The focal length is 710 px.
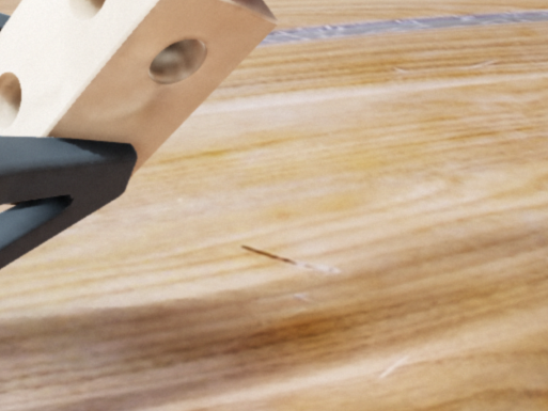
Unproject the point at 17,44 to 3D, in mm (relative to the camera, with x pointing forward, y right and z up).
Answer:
(130, -50, 32)

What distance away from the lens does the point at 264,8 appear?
0.429 feet

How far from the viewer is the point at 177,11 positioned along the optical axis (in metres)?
0.114

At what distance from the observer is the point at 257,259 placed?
261 millimetres

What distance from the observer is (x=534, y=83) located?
1.318 feet

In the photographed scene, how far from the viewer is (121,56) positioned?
11.6 cm

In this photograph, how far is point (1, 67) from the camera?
13.3 centimetres

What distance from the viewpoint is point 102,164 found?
0.132 meters

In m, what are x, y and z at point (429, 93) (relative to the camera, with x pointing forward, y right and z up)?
(0.381, 0.087, 0.060)

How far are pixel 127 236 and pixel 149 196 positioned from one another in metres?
0.027

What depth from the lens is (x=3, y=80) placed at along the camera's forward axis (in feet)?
0.442

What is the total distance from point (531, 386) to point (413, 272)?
64 millimetres

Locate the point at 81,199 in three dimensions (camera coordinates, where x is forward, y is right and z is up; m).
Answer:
(0.138, -0.038, 0.001)

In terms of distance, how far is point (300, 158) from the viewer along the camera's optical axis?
32.0 centimetres
